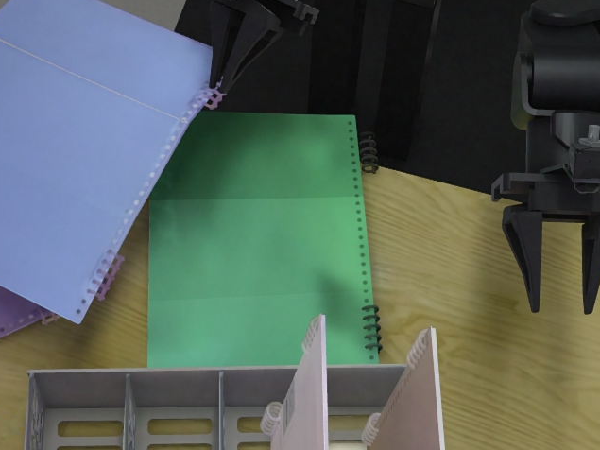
- the light blue spiral binder located at (27, 210) depth (from camera) (feet): 4.1
- depth order the grey file organizer located at (82, 396) vs the peach spiral binder located at (412, 438) - farther: grey file organizer
- the pale pink spiral notebook located at (303, 433) observed depth (feet): 3.6
